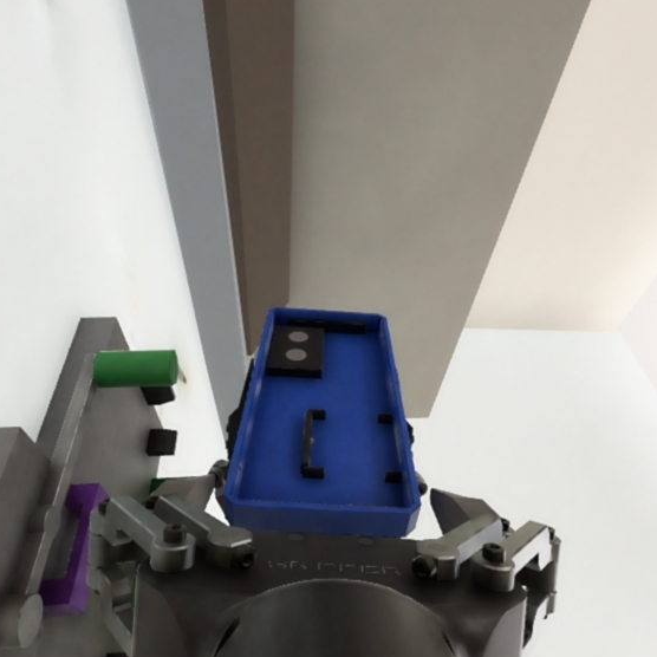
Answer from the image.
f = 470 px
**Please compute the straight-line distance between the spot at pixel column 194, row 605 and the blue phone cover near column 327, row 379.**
Approx. 19.8 centimetres.

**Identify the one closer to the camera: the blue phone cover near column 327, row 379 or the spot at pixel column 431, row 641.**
The spot at pixel column 431, row 641.

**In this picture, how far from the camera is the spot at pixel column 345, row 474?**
Approx. 22.6 centimetres.

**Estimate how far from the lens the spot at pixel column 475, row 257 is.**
Approx. 77.6 centimetres.

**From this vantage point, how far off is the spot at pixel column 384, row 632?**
Approx. 7.1 centimetres.

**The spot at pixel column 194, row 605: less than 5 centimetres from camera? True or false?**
False.

